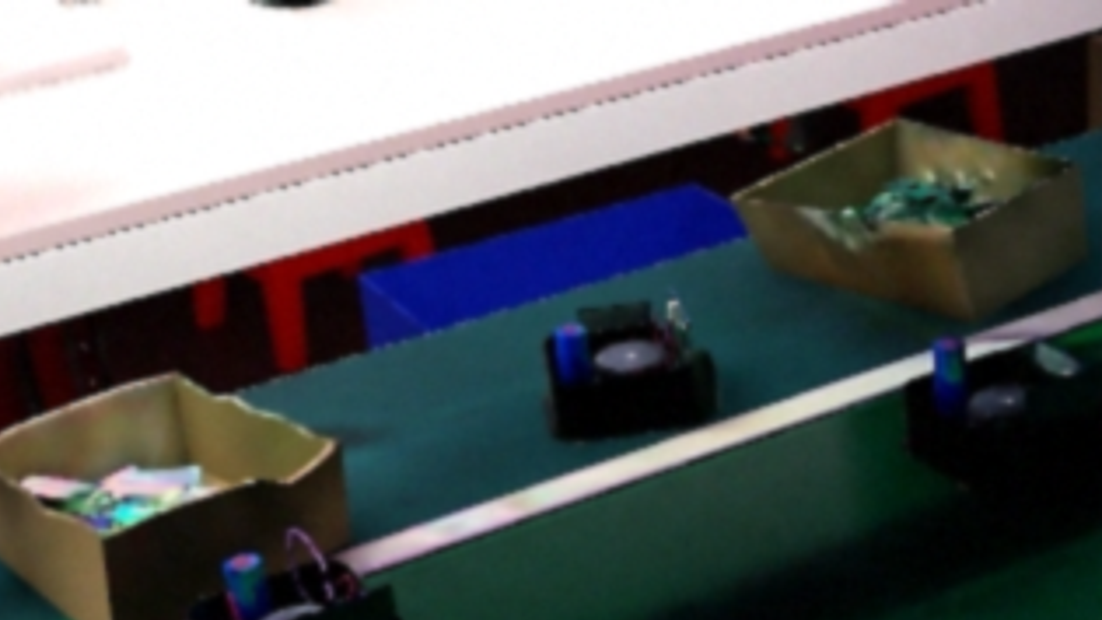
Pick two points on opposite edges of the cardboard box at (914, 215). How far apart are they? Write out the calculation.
Physical span ≈ 27.4 cm
Edges: (766, 179), (1087, 257)
Apparent span = √((1087 - 766)² + (257 - 179)²) = 330 px
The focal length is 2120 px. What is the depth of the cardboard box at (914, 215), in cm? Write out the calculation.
Distance = focal length × physical span / apparent span = 2120 × 27.4 / 330 = 176.0 cm
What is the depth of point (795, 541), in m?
1.401
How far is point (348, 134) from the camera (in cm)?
80.7
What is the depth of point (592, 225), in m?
3.411
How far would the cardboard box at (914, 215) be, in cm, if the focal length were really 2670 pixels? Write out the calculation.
Distance = focal length × physical span / apparent span = 2670 × 27.4 / 330 = 221.7 cm
